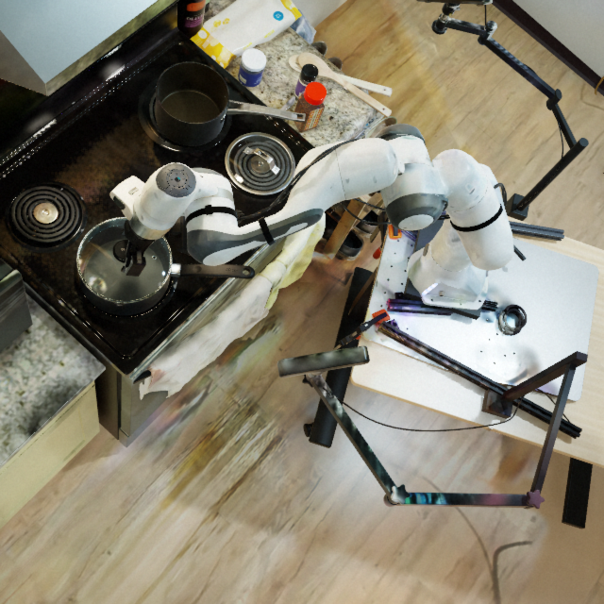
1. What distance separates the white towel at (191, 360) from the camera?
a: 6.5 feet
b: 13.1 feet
a: 6.5 feet
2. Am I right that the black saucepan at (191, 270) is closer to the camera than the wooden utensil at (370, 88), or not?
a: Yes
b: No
a: Yes
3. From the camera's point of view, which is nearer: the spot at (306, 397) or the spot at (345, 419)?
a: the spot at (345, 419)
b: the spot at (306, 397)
a: the spot at (345, 419)
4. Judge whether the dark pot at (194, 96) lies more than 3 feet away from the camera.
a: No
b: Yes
b: Yes
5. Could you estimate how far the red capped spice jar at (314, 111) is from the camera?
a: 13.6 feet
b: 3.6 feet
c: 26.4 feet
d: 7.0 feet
d: 7.0 feet
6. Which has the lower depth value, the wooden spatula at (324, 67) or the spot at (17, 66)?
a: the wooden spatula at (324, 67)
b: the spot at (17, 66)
b: the spot at (17, 66)
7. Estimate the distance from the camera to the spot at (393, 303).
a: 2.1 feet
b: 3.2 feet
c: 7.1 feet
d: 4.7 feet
c: 7.1 feet
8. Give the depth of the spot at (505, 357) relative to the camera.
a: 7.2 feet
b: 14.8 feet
a: 7.2 feet
